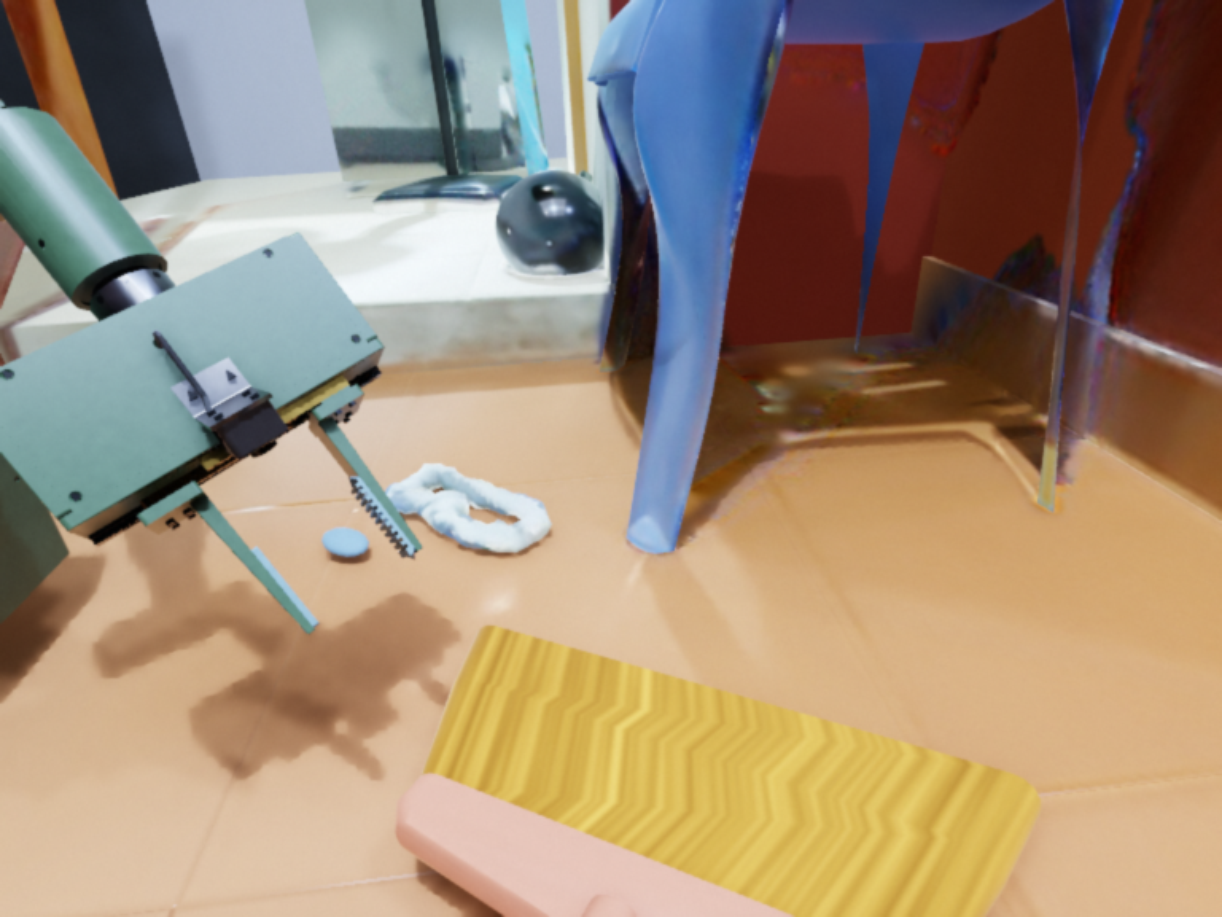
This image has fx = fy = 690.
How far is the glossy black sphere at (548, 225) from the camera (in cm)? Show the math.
Real span ≈ 16.1 cm
Endpoints: (545, 170), (552, 276)
Apparent span = √((552 - 545)² + (276 - 170)²) = 106 px
Depth = focal length × real span / apparent span = 690 × 16.1 / 106 = 104.8 cm
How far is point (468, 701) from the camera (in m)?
0.395
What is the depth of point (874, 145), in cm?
86.3
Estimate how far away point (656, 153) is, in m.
0.459
